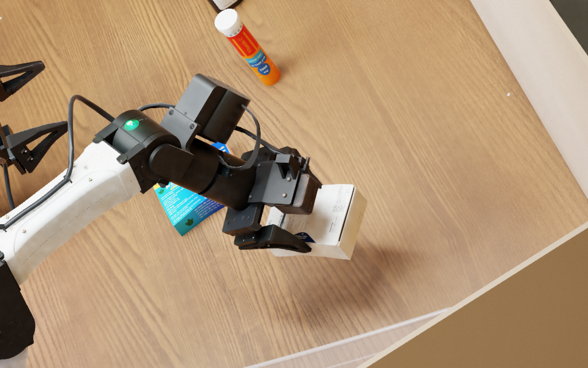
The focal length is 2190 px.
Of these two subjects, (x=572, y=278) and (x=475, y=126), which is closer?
(x=572, y=278)

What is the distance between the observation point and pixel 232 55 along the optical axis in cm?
296.1

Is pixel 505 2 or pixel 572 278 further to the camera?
pixel 505 2

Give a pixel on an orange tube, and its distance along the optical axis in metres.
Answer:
(237,39), 2.820 metres

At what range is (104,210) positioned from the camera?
94.59 inches

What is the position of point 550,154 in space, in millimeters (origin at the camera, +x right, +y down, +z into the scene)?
(310, -36, 2647)

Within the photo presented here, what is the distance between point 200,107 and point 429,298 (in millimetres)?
388

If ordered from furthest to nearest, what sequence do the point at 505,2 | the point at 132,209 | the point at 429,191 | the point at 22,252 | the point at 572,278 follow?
the point at 132,209 → the point at 429,191 → the point at 22,252 → the point at 505,2 → the point at 572,278

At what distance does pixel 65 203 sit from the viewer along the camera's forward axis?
236.5 centimetres

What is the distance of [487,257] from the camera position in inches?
102.68

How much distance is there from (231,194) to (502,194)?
36.0cm

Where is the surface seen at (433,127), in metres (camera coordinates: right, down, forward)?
(0.176, -0.071, 2.746)

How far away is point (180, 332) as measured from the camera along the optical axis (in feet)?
9.027

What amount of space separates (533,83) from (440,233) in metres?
0.318

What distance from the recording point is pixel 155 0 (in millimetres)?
3081

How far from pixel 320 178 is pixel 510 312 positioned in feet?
3.740

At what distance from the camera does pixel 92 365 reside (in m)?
2.785

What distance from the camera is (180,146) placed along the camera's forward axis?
242.2 centimetres
